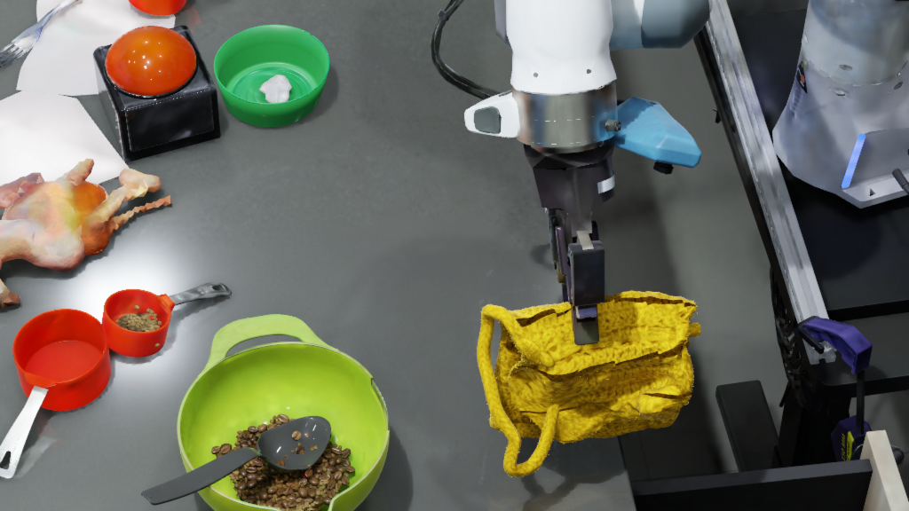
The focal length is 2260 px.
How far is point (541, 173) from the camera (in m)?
1.89
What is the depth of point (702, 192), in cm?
353.4
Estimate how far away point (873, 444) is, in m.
2.13
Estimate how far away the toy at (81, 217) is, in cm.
228.6
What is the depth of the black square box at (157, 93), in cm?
233.1
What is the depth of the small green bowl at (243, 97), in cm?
234.1
